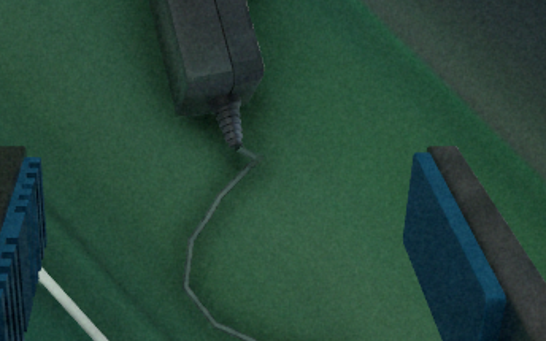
What distance separates the surface at (10, 184) from the camera (cm)? Roughly is fine. Reply in plain English.
=> The depth of the surface at (10, 184) is 16 centimeters.
Estimate the camera's range to the surface at (432, 18). Answer in cm. Roughly is fine. Reply in plain English.
=> As far as I can tell, the surface at (432, 18) is 32 centimeters from the camera.
What's the depth to the surface at (315, 2) (cm)? Roughly is fine. Reply in plain English.
=> The surface at (315, 2) appears at a camera distance of 31 centimeters.
At what distance from the camera does the surface at (342, 206) appear (cm)? Roughly is fine. Reply in plain English.
=> In camera coordinates, the surface at (342, 206) has a depth of 30 centimeters.
Please tell me the depth of the surface at (367, 216) as seen from the camera. Answer in cm. Roughly is fine. Reply in plain English.
=> Looking through the camera, the surface at (367, 216) is about 30 centimeters away.
What's the length of the vector from the surface at (361, 27) to the surface at (315, 2) (cm)? Roughly is fine. Reply in plain English.
=> Between the surface at (361, 27) and the surface at (315, 2), the distance is 2 centimeters.
How far apart are the surface at (296, 206) and the surface at (10, 184) in real space, point to point (cm)? Roughly is fine. Reply in plain English.
=> The vector from the surface at (296, 206) to the surface at (10, 184) has a length of 14 centimeters.
Can you measure the surface at (342, 206) to the surface at (432, 18) (cm)? Roughly is fine. Reply in plain English.
=> Taking depth into account, the surface at (342, 206) and the surface at (432, 18) are 8 centimeters apart.
